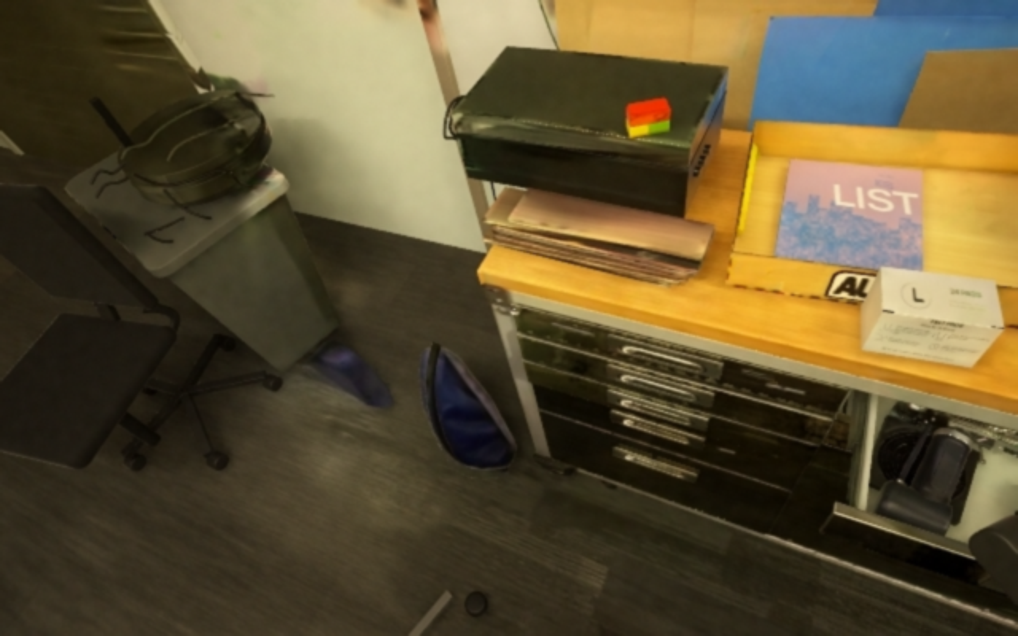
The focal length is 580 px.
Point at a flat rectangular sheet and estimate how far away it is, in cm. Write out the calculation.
Position in the image: (649, 237)
Endpoints: (518, 202), (707, 244)
Size in pixels = √((707 − 518)² + (244 − 202)²) = 194 px
Physical size ≈ 34.0 cm
Depth = focal length × physical size ÷ size in pixels = 580 × 34.0 ÷ 194 = 101.6 cm
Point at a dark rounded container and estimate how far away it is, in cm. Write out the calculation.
Position in the image: (199, 167)
Endpoints: (117, 155), (266, 155)
Size in pixels = 266 − 117 = 149 px
Physical size ≈ 43.7 cm
Depth = focal length × physical size ÷ size in pixels = 580 × 43.7 ÷ 149 = 170.1 cm
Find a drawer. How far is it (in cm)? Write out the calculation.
Position in the image: (600, 366)
Endpoints: (520, 345), (828, 429)
Size in pixels = √((828 − 520)² + (429 − 345)²) = 319 px
Physical size ≈ 57.4 cm
Depth = focal length × physical size ÷ size in pixels = 580 × 57.4 ÷ 319 = 104.4 cm
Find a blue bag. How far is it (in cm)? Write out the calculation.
Position in the image: (474, 430)
Endpoints: (431, 430), (491, 397)
Size in pixels = √((491 − 431)² + (430 − 397)²) = 68 px
Physical size ≈ 21.0 cm
Depth = focal length × physical size ÷ size in pixels = 580 × 21.0 ÷ 68 = 179.1 cm
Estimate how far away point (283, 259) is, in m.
1.964
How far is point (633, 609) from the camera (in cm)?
153.9
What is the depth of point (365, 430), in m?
2.022
